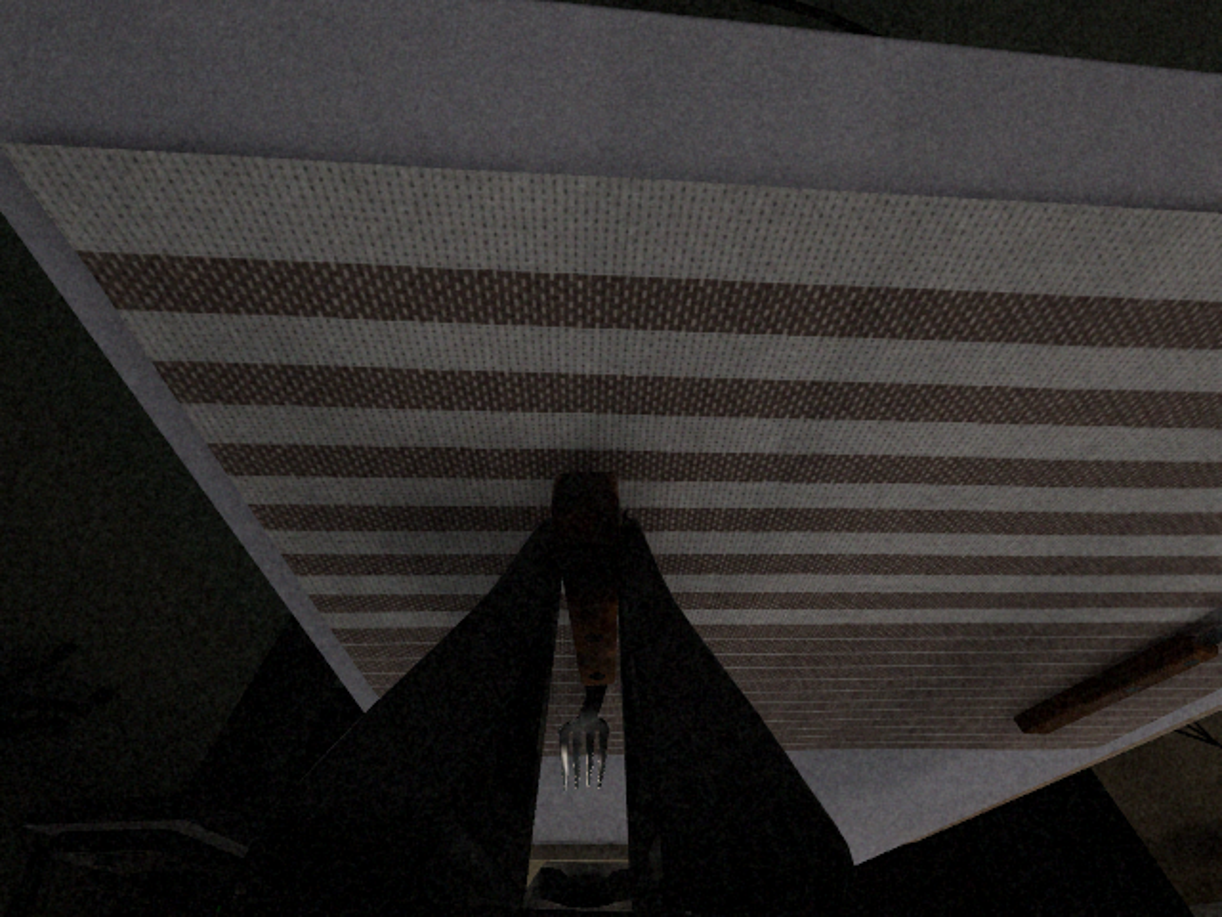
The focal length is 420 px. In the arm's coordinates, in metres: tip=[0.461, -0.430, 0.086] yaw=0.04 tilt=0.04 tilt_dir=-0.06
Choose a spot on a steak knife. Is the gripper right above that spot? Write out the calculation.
Steak knife: at (1138, 669)
Spot straight below the gripper: (590, 496)
Error right in the picture ≈ 0.255 m
Error up in the picture ≈ -0.115 m
Picture right, in the arm's axes = (cos(yaw), sin(yaw)) = (cos(0.04), sin(0.04)) = (0.999, 0.040)
Picture up, in the arm's axes = (-sin(yaw), cos(yaw)) = (-0.040, 0.999)
Move = error right × picture right + error up × picture up = 0.255 × (0.999, 0.040) + (-0.115) × (-0.040, 0.999) = (0.259, -0.105) m
Target = tip + move = (0.461, -0.430) + (0.259, -0.105) = (0.720, -0.535) m
Distance to move = √(0.259² + (-0.105)²) = 0.279 m
Lined up (within 0.02 m)? 0.279 ≥ 0.02, so no
